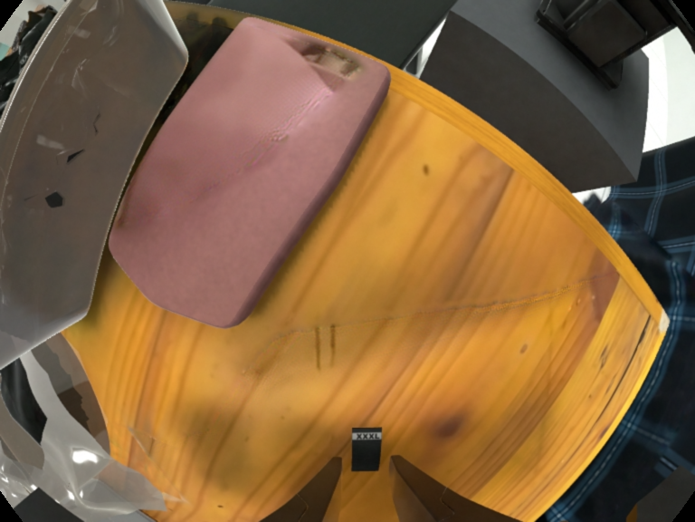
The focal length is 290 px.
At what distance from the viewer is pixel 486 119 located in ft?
0.54

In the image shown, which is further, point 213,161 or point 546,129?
point 546,129

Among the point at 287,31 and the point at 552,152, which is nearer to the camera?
the point at 287,31

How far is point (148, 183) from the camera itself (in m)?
0.08

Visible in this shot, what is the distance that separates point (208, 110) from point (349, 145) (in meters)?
0.05

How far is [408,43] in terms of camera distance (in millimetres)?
283

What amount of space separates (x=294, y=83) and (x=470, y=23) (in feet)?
0.32

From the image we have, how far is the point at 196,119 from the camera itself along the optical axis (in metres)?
0.08

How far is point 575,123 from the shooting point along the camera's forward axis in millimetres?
109

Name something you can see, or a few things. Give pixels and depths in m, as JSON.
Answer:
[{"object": "pink block", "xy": [217, 158], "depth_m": 0.080}]

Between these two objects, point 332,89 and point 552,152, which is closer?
point 332,89

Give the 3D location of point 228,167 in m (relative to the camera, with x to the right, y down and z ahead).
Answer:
(-0.037, -0.029, 0.080)

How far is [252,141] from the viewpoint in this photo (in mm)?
80

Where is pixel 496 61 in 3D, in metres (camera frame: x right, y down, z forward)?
(0.078, -0.104, 0.110)

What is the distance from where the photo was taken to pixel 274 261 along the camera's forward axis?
81 mm

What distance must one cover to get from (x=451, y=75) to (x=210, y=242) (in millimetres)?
166

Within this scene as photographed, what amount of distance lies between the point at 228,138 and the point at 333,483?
116 millimetres

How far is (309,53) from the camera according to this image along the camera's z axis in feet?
0.26
